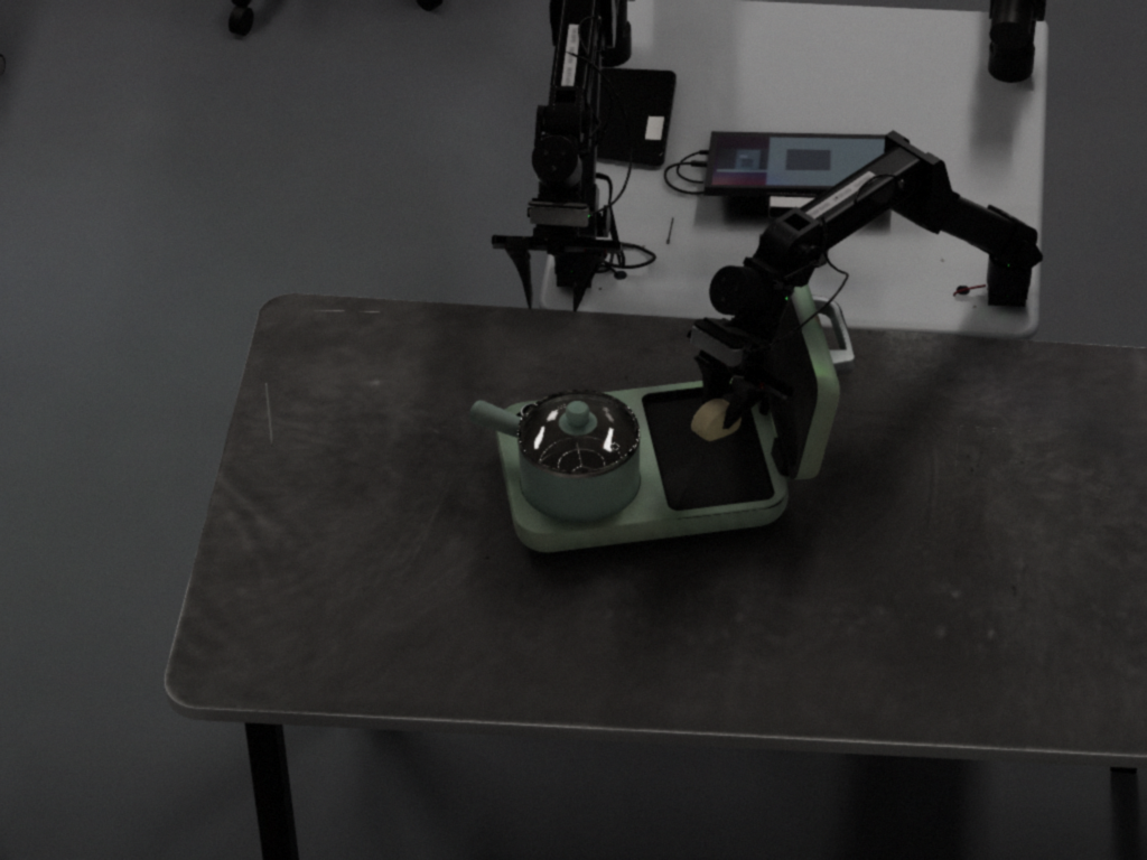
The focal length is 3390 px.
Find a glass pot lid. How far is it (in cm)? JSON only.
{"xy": [605, 424], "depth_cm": 434.0}
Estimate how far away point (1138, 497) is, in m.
4.446
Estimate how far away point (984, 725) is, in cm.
415.7
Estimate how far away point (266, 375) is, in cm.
466.6
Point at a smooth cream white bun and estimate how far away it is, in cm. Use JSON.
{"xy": [711, 418], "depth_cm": 431.1}
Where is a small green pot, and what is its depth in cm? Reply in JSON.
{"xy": [614, 488], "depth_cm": 433.4}
